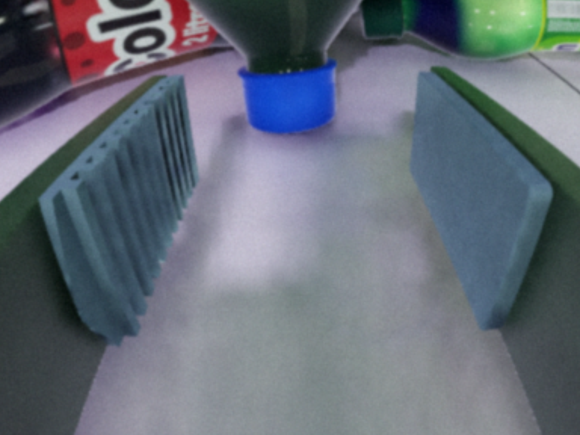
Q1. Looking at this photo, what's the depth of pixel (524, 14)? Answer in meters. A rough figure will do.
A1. 0.14 meters

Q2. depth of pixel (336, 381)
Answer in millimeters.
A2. 64 millimeters

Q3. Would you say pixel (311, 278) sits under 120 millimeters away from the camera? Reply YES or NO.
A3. YES

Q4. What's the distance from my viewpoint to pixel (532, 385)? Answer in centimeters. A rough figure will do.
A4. 4 centimeters

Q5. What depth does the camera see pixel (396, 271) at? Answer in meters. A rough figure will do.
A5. 0.08 meters

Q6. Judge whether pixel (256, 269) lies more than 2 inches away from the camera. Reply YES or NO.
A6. YES

